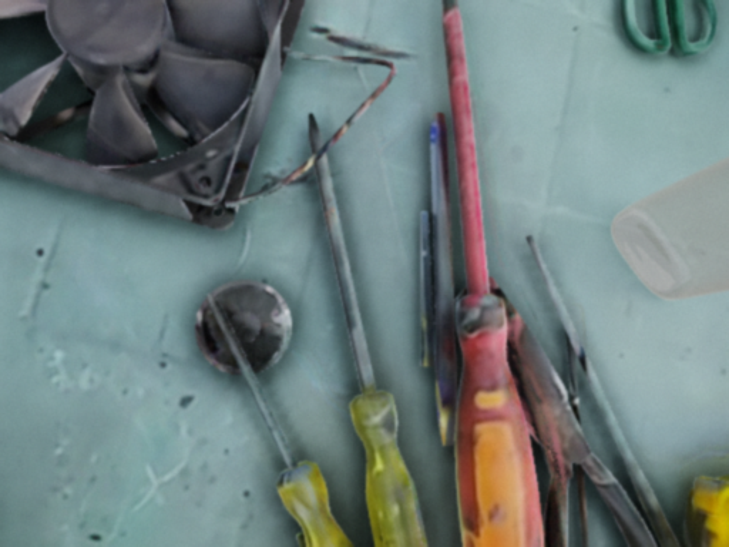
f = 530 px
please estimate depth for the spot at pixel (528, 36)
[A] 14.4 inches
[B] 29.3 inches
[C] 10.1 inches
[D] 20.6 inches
[C]
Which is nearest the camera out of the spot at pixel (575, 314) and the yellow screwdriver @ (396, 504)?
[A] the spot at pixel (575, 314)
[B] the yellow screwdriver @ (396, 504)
[B]
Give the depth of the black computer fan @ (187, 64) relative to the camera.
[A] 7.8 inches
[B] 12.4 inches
[A]
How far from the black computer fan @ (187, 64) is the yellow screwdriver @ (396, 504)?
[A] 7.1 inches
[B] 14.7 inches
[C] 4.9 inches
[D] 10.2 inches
[A]
